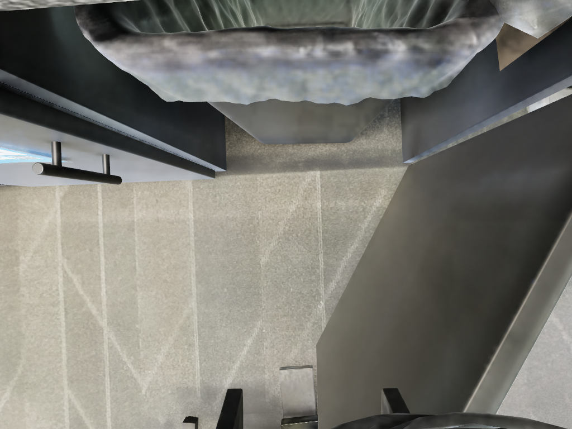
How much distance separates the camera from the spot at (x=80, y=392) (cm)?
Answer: Roughly 98.7 cm.
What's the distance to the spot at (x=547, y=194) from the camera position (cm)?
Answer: Approximately 28.9 cm.
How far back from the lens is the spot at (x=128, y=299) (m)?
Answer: About 0.978 m.
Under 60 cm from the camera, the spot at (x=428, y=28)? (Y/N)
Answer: Y
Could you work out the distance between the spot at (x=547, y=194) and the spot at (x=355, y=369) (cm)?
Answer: That's roughly 33.7 cm.
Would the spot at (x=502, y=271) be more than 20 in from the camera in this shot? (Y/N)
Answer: N
